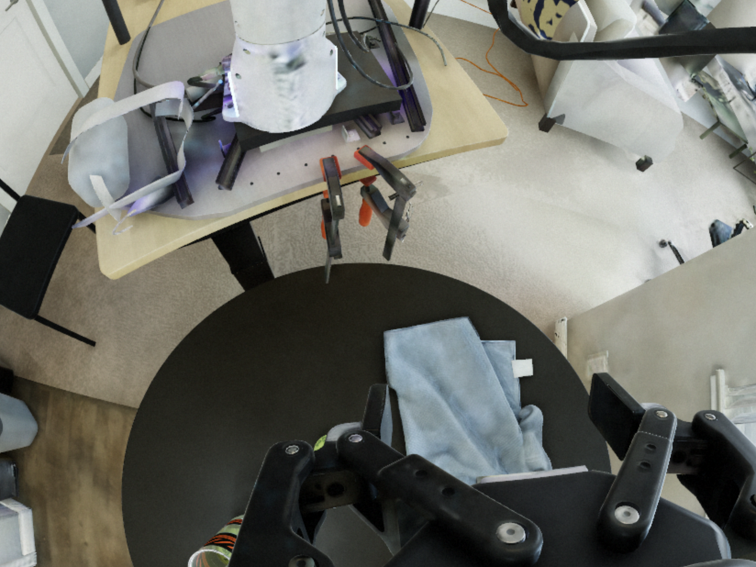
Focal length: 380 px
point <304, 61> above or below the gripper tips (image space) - Above.
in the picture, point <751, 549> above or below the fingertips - Below.
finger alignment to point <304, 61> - Left by 168 mm / up by 266 mm.
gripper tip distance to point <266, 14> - 408 mm.
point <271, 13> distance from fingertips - 406 mm.
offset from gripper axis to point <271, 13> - Left by 183 mm / up by 297 mm.
